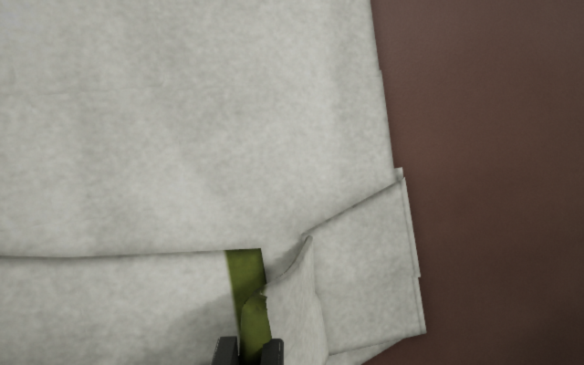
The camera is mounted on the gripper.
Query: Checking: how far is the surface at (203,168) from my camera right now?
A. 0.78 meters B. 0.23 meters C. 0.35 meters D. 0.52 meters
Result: B. 0.23 meters
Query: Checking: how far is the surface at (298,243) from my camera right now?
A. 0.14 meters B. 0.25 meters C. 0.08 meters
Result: B. 0.25 meters
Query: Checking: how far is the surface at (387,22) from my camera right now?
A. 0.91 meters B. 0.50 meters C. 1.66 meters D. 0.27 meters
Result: D. 0.27 meters
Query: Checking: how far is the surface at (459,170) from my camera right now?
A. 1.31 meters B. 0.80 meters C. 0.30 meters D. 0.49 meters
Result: C. 0.30 meters
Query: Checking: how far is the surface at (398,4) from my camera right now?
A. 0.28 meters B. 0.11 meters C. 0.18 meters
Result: A. 0.28 meters
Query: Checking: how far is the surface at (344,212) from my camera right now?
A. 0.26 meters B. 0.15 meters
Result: A. 0.26 meters
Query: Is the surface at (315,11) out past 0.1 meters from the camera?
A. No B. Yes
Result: B. Yes
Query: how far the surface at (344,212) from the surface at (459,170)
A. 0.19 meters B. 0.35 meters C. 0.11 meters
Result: C. 0.11 meters
